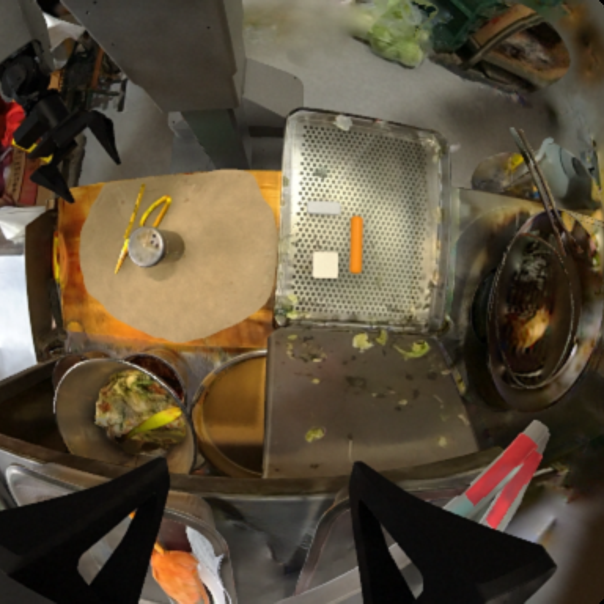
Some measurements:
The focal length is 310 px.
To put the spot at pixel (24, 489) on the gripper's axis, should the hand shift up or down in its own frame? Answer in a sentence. In the tool frame, the vertical direction toward the spot at pixel (24, 489) is down.
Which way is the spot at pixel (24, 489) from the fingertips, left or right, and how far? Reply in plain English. Roughly 218 millimeters to the left for the spot at pixel (24, 489).
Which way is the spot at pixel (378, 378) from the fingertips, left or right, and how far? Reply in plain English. Roughly 151 millimeters to the right for the spot at pixel (378, 378).
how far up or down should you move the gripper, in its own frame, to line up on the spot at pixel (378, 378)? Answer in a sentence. The up/down offset of the spot at pixel (378, 378) from the tool axis, in gripper coordinates, is 105 millimeters down.
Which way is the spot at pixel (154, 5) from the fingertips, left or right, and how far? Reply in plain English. Roughly 133 millimeters to the left for the spot at pixel (154, 5).
